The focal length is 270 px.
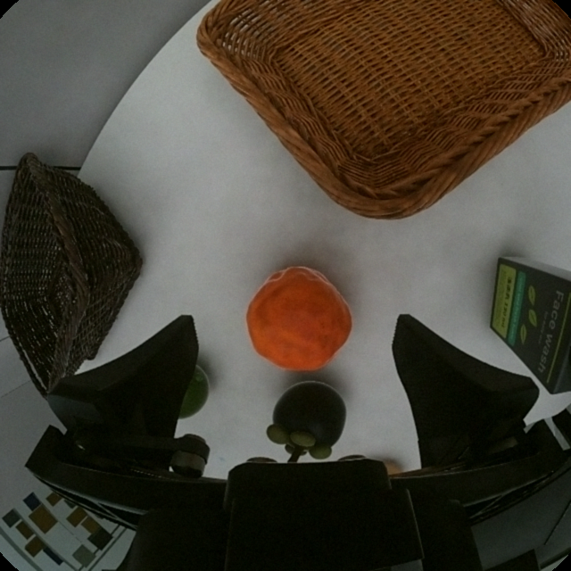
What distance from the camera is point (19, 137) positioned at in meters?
0.148

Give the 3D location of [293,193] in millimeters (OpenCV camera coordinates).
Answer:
(7, -72, 202)

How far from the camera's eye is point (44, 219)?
234mm

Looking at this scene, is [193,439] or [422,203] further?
[422,203]

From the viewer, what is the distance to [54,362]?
0.201 meters

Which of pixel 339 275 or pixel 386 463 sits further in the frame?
pixel 386 463

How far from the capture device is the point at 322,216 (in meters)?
0.201

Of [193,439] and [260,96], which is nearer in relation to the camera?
[193,439]

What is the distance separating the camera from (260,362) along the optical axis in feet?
0.811

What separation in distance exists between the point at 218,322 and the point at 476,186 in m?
0.255

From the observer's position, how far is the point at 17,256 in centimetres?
23.4

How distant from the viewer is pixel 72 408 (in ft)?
0.167

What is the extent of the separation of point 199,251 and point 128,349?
18.1 centimetres

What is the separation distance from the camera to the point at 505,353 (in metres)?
0.181

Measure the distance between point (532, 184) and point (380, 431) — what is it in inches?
10.54

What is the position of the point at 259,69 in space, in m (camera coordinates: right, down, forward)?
(-0.020, -0.161, 0.155)

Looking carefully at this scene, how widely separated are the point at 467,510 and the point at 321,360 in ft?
0.428

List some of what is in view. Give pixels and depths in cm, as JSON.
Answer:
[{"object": "orange brown wicker basket", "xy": [409, 188], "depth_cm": 11.6}, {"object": "dark brown wicker basket", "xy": [105, 240], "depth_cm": 20.7}, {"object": "orange tangerine", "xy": [280, 316], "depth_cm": 16.0}, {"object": "dark mangosteen", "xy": [303, 432], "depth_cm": 17.9}]
